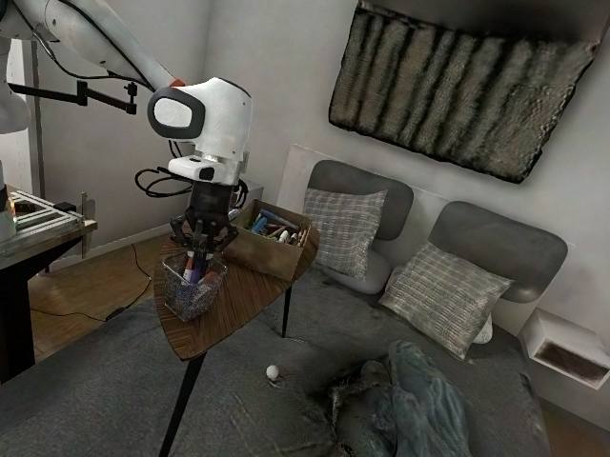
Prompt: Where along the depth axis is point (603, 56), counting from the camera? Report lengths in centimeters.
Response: ~151.3 cm

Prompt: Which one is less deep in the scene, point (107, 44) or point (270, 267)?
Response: Point (107, 44)

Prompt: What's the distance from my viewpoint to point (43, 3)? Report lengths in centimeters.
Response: ~55.9 cm

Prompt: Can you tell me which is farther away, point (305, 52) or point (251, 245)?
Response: Point (305, 52)

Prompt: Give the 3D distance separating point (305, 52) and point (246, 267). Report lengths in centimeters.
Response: ~170.8 cm

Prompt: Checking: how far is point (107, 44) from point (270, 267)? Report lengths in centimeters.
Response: ~58.1 cm

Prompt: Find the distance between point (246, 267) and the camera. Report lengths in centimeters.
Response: ~89.3 cm

